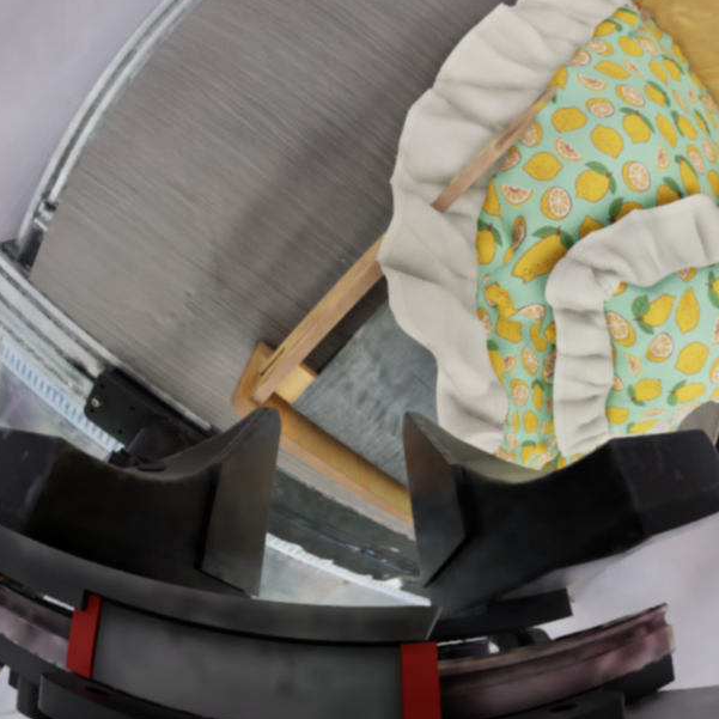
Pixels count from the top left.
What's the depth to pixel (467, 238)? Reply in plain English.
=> The camera is 213 millimeters from pixel (467, 238).
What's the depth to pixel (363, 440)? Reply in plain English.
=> The camera is 292 millimeters from pixel (363, 440).
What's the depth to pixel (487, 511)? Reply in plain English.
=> The camera is 66 millimeters from pixel (487, 511).
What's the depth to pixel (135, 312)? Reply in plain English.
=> The camera is 314 millimeters from pixel (135, 312).
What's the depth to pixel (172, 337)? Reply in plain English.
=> The camera is 328 millimeters from pixel (172, 337).
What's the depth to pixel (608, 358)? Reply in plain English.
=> The camera is 200 millimeters from pixel (608, 358).
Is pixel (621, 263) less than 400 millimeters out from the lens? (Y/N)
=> Y
